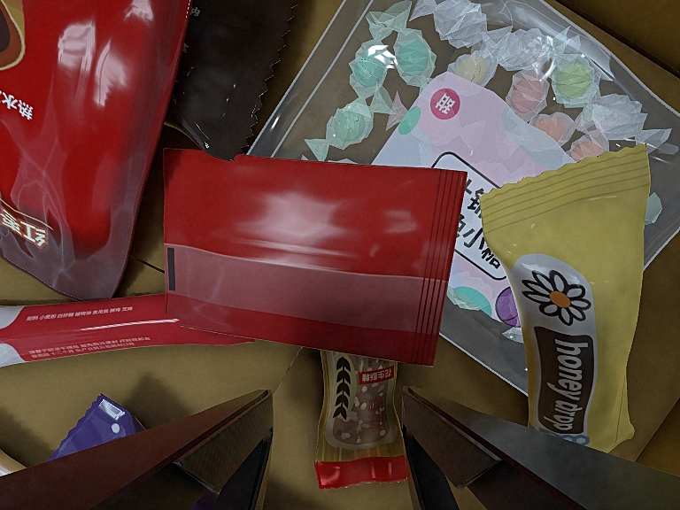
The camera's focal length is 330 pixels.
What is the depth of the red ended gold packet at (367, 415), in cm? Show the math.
True size ~ 2.4 cm
Edges: (319, 420), (396, 413)
Apparent size = sqrt((396 - 319)**2 + (420 - 413)**2) = 77 px
Distance = focal length * true size / apparent size = 330 * 2.4 / 77 = 10.3 cm
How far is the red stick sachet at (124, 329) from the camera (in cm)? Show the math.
True size ~ 1.7 cm
Edges: (122, 297), (126, 348)
Apparent size = sqrt((126 - 122)**2 + (348 - 297)**2) = 51 px
Distance = focal length * true size / apparent size = 330 * 1.7 / 51 = 11.0 cm
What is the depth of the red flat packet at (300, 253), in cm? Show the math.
True size ~ 8.3 cm
Edges: (163, 239), (450, 269)
Apparent size = sqrt((450 - 163)**2 + (269 - 239)**2) = 289 px
Distance = focal length * true size / apparent size = 330 * 8.3 / 289 = 9.5 cm
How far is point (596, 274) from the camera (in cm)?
6.9
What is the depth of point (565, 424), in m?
0.095
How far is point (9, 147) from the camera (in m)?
0.086
